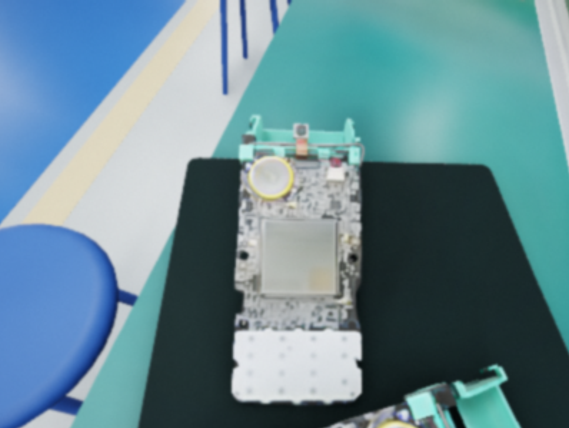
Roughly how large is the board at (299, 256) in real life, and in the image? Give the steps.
Real size: about 14.7 cm
Edge pixels: (296, 404), (303, 124)
Size in pixels = sqrt((303 - 296)^2 + (404 - 124)^2) = 280 px
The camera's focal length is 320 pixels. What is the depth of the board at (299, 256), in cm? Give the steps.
Distance from the camera = focal length * real size / size in pixels = 320 * 14.7 / 280 = 16.8 cm
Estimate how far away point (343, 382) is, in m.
0.16
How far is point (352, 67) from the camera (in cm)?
31.8
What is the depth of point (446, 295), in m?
0.19
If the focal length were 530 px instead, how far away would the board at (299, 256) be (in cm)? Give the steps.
Distance from the camera = focal length * real size / size in pixels = 530 * 14.7 / 280 = 27.8 cm
